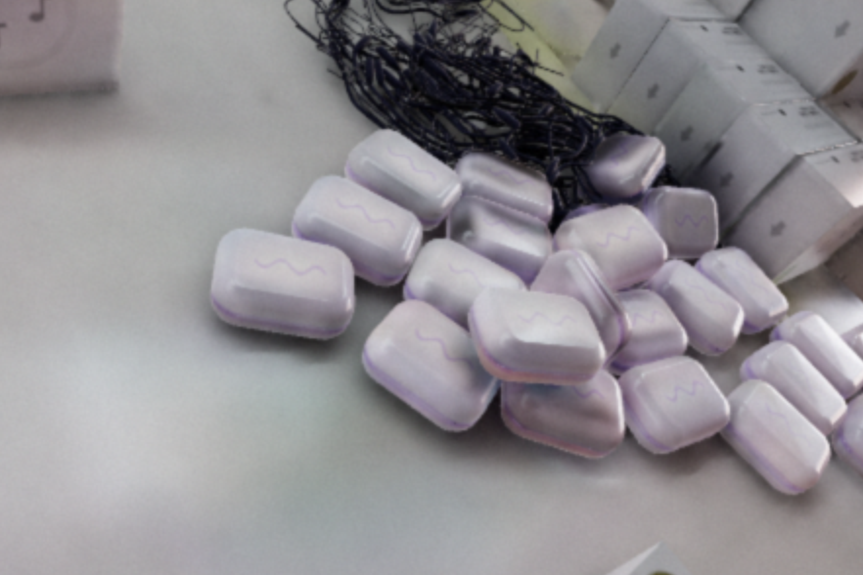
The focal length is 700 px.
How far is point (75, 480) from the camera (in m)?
0.243
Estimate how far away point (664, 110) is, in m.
0.521
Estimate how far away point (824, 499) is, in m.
0.397
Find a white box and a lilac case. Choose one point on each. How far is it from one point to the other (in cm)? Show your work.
White box: pixel (728, 169), depth ≈ 48.2 cm
Lilac case: pixel (376, 229), depth ≈ 34.4 cm
Offset in the image plane ≈ 23.9 cm
Depth offset = 48.2 - 34.4 = 13.8 cm
Distance = √(offset in the image plane² + depth offset²) = √(23.9² + 13.8²) = 27.6 cm
